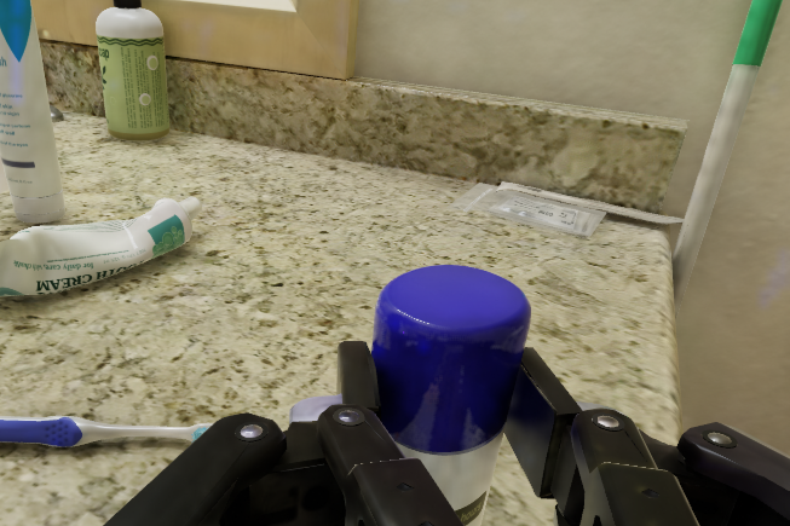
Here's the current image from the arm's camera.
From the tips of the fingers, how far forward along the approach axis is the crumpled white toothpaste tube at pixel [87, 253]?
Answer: 24 centimeters
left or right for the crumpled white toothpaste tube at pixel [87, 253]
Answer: Left
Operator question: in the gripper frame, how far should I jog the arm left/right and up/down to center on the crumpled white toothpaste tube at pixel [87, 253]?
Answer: Left by 17 centimeters, then down by 3 centimeters
